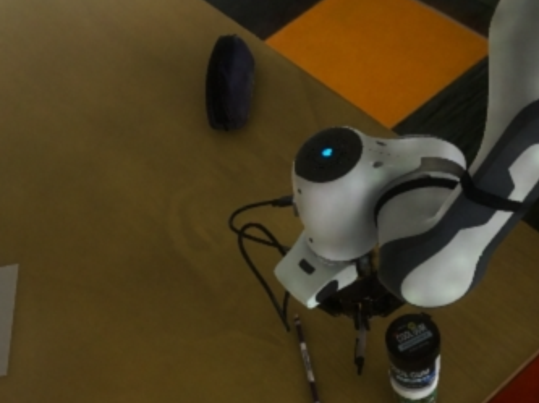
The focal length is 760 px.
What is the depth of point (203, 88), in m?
1.42
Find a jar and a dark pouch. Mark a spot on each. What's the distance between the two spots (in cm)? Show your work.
Jar: at (415, 381), depth ≈ 91.8 cm
Dark pouch: at (237, 60), depth ≈ 135.3 cm
Gap in the image plane ≈ 55.5 cm
Depth gap = 135.3 − 91.8 = 43.5 cm
Distance = √(gap in the image plane² + depth gap²) = √(55.5² + 43.5²) = 70.5 cm
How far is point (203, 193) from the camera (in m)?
1.28
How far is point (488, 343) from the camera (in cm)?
104.1
